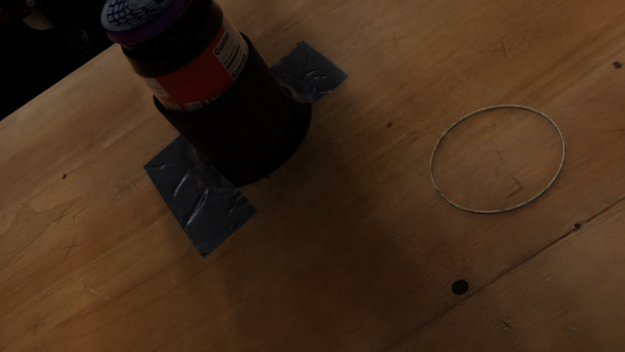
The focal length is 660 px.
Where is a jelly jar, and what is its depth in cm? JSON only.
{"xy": [166, 63], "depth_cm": 40.7}
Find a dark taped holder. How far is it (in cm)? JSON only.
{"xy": [185, 173], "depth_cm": 50.5}
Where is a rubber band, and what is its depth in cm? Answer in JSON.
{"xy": [528, 108], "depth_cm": 40.2}
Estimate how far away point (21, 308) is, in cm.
49.7
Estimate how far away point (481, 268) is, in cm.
35.7
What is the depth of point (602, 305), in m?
0.319
